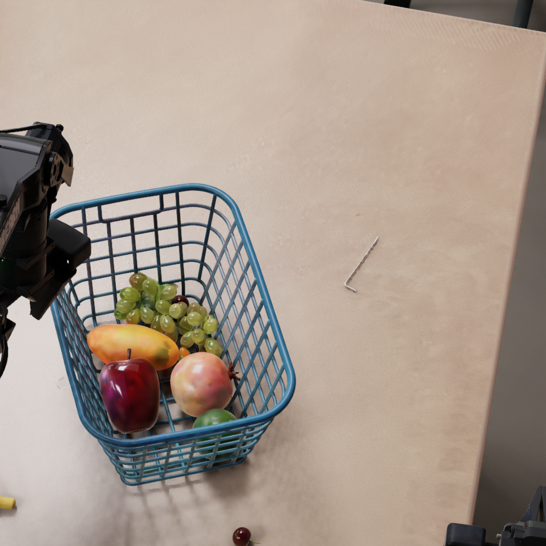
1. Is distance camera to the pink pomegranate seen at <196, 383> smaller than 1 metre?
No.
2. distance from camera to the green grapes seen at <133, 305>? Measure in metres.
2.37
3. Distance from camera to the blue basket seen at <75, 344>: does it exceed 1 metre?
Yes.
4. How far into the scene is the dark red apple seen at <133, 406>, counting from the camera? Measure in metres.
2.27
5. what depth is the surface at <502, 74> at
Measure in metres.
2.71
